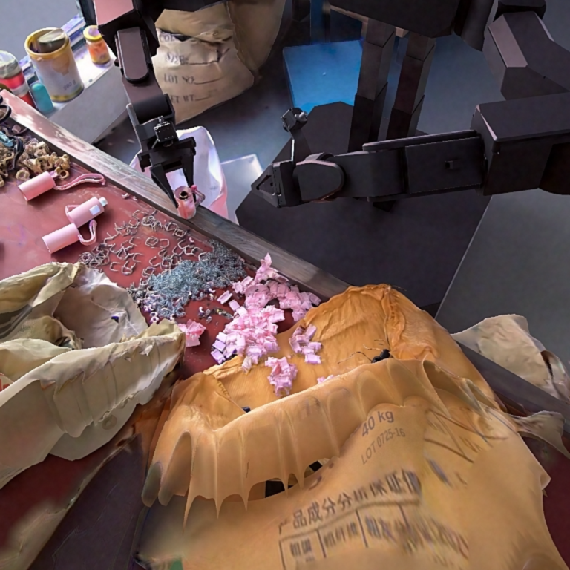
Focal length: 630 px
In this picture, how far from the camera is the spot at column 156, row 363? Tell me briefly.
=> Somewhere near 90.3 cm.
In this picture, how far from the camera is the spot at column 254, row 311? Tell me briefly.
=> Somewhere near 104.6 cm.
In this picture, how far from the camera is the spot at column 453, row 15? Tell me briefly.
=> Somewhere near 109.9 cm.
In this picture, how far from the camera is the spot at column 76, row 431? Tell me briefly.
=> Somewhere near 87.0 cm.
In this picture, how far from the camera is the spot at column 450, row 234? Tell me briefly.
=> Somewhere near 171.4 cm.
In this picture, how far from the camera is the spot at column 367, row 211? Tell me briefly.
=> Somewhere near 175.3 cm.
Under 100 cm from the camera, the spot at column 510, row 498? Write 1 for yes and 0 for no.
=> 1
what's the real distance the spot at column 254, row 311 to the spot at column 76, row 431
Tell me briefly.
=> Around 33.4 cm.
